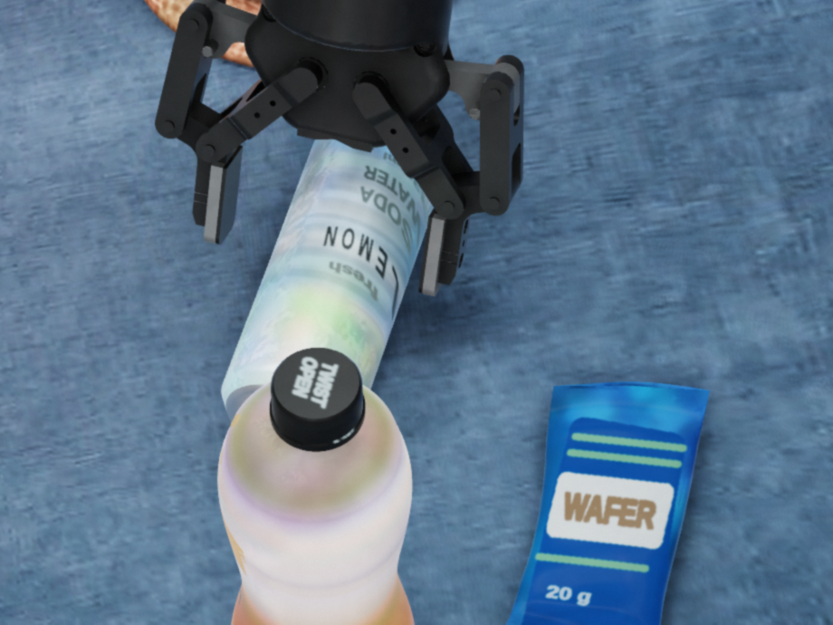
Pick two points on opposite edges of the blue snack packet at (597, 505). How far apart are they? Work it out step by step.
Real size ~ 5.6 cm
Edge pixels: (542, 494), (682, 522)
Size in pixels = sqrt((682 - 542)**2 + (522 - 494)**2) = 143 px
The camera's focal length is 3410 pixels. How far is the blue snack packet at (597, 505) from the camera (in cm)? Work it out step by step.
Depth = focal length * real size / size in pixels = 3410 * 5.6 / 143 = 133.5 cm
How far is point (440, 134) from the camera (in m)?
1.363
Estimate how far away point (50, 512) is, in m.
1.362
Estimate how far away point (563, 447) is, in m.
1.349
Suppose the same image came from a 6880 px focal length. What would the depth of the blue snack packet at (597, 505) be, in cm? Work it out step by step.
Depth = focal length * real size / size in pixels = 6880 * 5.6 / 143 = 269.4 cm
